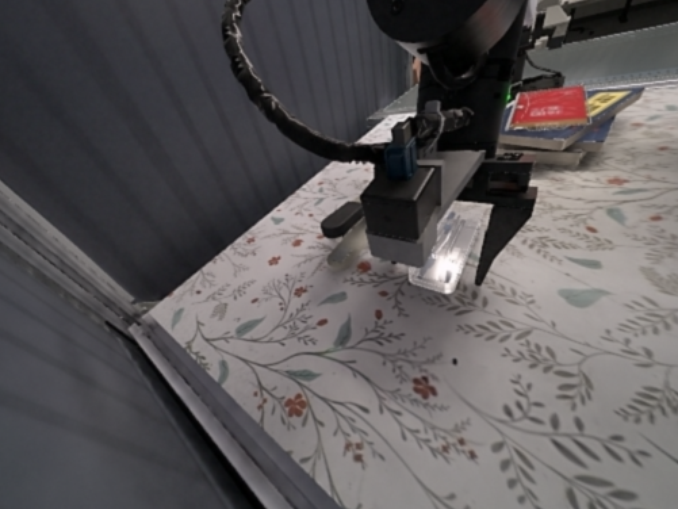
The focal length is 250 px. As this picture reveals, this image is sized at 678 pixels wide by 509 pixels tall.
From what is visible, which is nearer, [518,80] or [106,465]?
[106,465]

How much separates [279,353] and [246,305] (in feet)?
0.25

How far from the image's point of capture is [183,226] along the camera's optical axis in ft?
1.22

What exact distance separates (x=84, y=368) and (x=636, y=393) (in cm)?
34.2

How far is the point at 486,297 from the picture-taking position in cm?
22.4

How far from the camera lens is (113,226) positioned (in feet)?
0.98

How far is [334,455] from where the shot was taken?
162mm

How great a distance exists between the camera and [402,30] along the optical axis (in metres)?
0.10

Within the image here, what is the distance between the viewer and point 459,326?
0.685 feet

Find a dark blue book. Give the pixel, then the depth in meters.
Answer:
(598,108), 0.352 meters

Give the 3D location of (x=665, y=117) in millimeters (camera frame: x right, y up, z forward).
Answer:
(437, 190, 376)

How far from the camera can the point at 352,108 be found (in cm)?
65.5

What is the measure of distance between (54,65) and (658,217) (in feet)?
1.97

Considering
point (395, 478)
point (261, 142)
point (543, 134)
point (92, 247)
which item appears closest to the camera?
point (395, 478)

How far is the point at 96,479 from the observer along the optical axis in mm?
92

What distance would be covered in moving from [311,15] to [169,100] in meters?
0.35

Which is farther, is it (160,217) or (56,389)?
(160,217)

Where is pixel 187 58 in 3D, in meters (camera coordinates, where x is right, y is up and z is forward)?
(-0.213, 0.271, 0.316)
